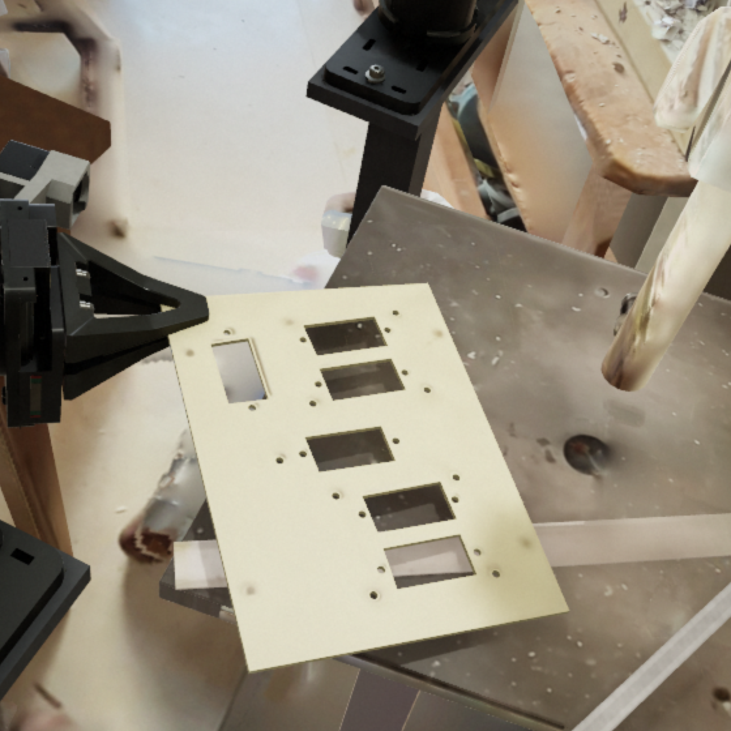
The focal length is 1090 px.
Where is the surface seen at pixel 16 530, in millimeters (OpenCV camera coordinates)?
(-147, 69, 459)

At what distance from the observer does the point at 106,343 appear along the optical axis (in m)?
0.521

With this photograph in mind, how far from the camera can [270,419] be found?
1.731ft

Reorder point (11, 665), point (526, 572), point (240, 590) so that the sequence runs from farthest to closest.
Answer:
point (526, 572), point (240, 590), point (11, 665)

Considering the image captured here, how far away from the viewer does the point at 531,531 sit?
521 mm

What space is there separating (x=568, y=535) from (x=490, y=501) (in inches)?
1.68

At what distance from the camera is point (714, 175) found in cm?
38.8

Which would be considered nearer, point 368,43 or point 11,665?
point 11,665

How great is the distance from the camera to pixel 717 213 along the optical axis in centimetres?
43.1

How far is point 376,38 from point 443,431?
1.063ft

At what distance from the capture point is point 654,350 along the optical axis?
0.496m

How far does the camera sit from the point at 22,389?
52.4cm

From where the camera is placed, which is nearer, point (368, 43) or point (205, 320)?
point (205, 320)

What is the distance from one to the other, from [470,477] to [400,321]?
10.2 cm

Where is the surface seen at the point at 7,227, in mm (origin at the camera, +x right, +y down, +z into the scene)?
(-164, -63, 500)

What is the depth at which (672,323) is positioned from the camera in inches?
18.96

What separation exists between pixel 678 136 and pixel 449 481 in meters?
0.435

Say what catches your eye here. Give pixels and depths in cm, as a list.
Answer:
- cream panel (332,559): 48.6 cm
- flat metal bar (701,539): 54.2 cm
